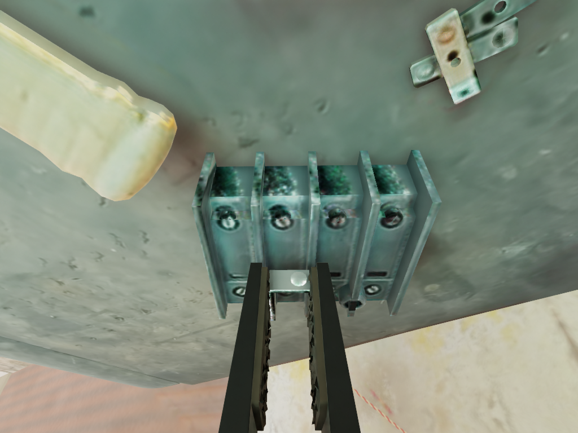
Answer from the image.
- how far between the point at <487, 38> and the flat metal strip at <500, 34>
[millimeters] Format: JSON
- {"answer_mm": 3}
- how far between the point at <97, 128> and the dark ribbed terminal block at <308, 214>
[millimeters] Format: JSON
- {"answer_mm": 73}
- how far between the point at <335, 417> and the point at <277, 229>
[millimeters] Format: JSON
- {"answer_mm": 66}
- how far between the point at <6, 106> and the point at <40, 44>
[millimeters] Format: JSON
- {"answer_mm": 18}
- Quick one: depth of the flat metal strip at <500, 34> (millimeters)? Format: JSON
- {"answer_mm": 91}
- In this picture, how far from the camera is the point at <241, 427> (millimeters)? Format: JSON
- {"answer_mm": 77}
